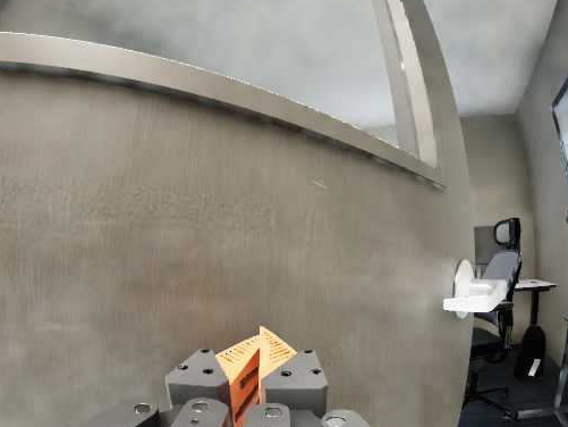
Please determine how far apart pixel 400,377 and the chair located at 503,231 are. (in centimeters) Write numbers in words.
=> One hundred seventy-nine centimetres
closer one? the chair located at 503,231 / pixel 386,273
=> Pixel 386,273
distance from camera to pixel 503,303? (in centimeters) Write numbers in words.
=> One hundred sixteen centimetres
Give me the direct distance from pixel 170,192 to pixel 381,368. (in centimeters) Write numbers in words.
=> Twenty-three centimetres
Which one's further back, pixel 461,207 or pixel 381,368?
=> Pixel 461,207
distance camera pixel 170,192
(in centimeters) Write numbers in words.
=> Fourteen centimetres
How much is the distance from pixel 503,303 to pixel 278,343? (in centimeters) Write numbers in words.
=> One hundred sixty-one centimetres
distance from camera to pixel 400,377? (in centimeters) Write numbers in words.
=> Twenty-five centimetres
